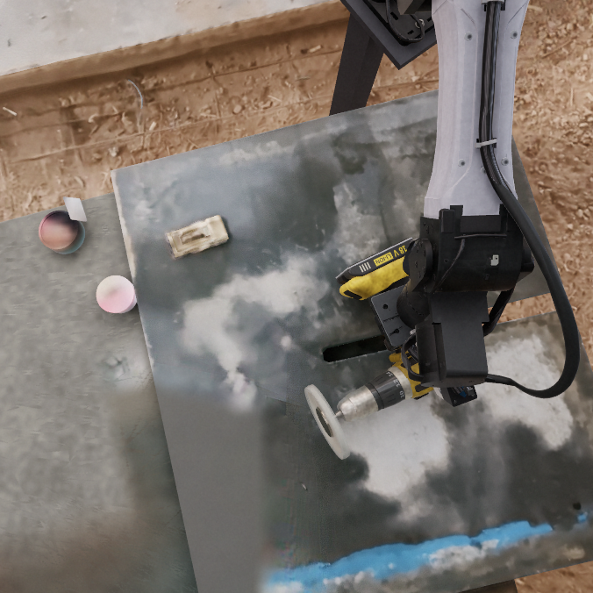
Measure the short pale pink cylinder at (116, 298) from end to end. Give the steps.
True size ≈ 5.4 cm
Endpoints: (116, 275), (116, 313)
Size in pixels = 313 - 275 = 38 px
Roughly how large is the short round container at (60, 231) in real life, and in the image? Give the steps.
True size ≈ 7.4 cm
Endpoints: (47, 247), (83, 209)
Size in pixels = sqrt((83 - 47)^2 + (247 - 209)^2) = 52 px
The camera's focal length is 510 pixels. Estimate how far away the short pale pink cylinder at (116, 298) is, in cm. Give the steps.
Distance = focal length * true size / size in pixels = 510 * 5.4 / 38 = 72.5 cm
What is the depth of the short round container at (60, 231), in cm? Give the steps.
Distance = focal length * true size / size in pixels = 510 * 7.4 / 52 = 72.6 cm
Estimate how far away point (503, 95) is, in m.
0.386
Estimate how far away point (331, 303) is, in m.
0.709
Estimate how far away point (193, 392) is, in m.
0.700
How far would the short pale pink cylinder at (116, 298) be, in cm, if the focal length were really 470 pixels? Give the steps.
Distance = focal length * true size / size in pixels = 470 * 5.4 / 38 = 66.8 cm
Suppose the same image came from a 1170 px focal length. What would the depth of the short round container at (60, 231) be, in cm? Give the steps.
Distance = focal length * true size / size in pixels = 1170 * 7.4 / 52 = 166.5 cm
